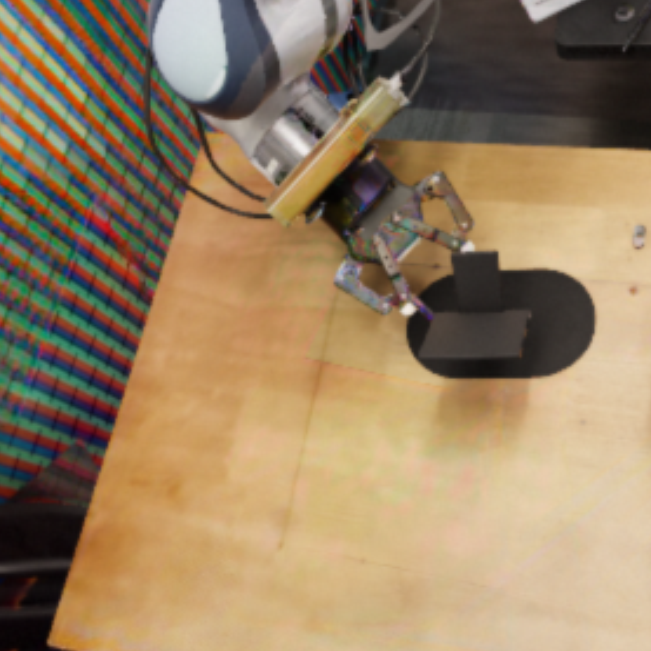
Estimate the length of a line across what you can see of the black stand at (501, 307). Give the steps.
Actual size ≈ 11.0 cm
Edges: (501, 270), (501, 378)
Apparent size = 378 - 270 = 108 px
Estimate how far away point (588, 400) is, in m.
0.766
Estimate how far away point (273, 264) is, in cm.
90.4
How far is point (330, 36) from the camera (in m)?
0.658
